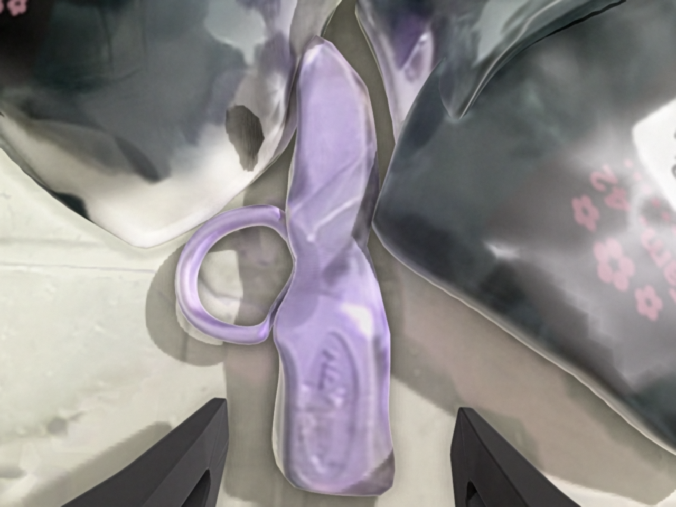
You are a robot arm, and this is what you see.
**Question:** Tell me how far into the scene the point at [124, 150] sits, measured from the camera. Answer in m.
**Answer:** 0.138 m.

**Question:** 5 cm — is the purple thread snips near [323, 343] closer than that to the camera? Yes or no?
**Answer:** No.

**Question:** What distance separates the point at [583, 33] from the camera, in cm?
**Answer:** 12.0 cm.

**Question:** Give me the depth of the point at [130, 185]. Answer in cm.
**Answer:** 14.0 cm.

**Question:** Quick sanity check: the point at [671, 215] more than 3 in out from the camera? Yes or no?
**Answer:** Yes.

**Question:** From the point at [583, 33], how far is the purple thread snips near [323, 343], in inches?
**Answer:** 3.9 in.

